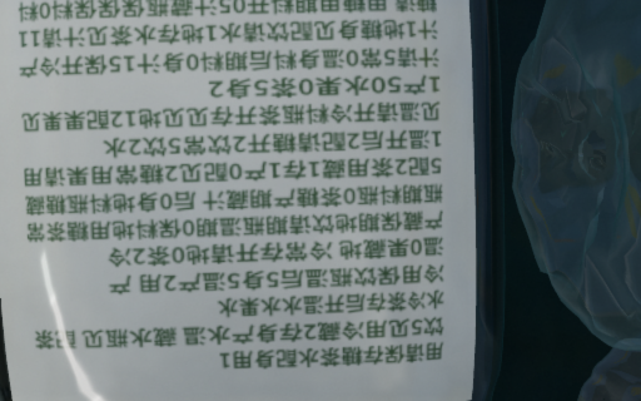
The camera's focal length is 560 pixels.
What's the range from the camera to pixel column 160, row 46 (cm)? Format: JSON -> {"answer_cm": 5.1}
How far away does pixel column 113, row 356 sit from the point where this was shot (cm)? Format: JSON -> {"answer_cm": 5.3}
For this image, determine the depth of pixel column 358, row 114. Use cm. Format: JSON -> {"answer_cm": 5.2}
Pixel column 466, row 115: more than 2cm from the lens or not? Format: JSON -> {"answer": true}
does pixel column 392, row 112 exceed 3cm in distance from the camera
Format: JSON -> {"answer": true}
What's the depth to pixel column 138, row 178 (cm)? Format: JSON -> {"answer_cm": 5.2}
